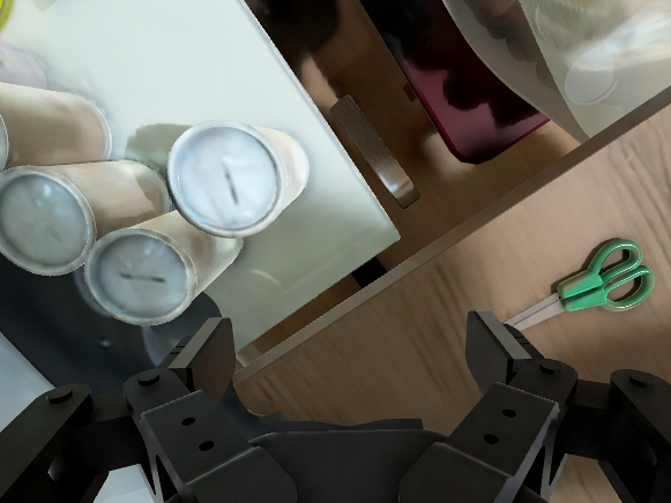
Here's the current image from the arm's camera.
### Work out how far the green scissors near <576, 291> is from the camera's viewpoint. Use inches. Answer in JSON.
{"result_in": 10.9}

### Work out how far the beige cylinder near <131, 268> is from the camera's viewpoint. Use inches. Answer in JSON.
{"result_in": 10.1}

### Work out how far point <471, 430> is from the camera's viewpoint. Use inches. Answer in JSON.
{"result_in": 2.8}

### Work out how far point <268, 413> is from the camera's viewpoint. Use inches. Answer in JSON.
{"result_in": 12.9}

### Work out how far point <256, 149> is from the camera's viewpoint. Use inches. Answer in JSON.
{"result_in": 9.0}

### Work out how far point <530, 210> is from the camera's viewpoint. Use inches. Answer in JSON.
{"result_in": 10.8}

